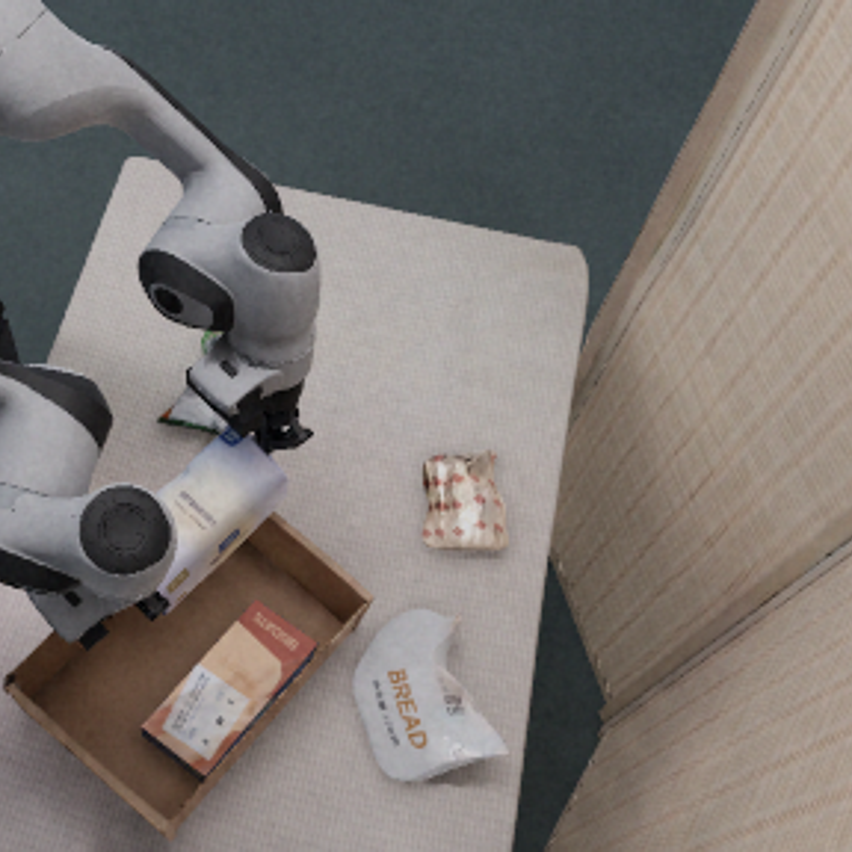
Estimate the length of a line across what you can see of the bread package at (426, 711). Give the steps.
True size ≈ 20.0 cm
Opposite edges: (394, 618), (446, 769)
Size in pixels = √((446 - 394)² + (769 - 618)²) = 160 px
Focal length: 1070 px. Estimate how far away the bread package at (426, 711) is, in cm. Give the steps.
Distance from the camera = focal length · true size / size in pixels = 1070 · 20.0 / 160 = 133.8 cm
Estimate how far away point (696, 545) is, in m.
1.616
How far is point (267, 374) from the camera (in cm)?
106.2
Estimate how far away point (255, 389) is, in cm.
106.3
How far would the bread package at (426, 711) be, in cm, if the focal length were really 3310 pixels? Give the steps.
Distance from the camera = focal length · true size / size in pixels = 3310 · 20.0 / 160 = 413.8 cm
